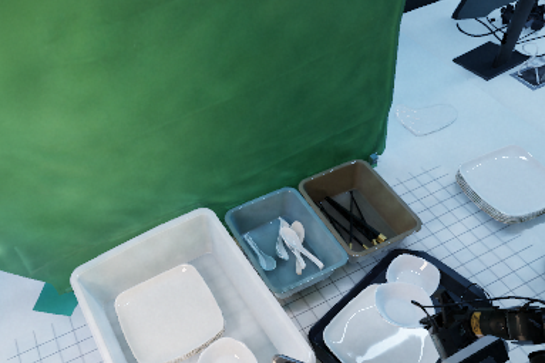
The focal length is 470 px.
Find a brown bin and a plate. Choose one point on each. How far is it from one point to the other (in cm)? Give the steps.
Brown bin: pixel (346, 175), depth ~ 142.2 cm
Plate: pixel (491, 177), depth ~ 140.2 cm
Gap across the image ~ 42.4 cm
Depth gap = 142.2 - 140.2 = 2.0 cm
Straight-line distance = sqrt(gap across the image**2 + depth gap**2) = sqrt(42.4**2 + 2.0**2) = 42.4 cm
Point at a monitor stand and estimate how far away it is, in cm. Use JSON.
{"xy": [488, 54], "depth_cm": 180.4}
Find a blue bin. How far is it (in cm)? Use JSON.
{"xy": [254, 218], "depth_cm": 137.2}
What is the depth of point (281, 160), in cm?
133.1
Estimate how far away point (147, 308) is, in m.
1.227
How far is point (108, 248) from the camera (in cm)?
127.9
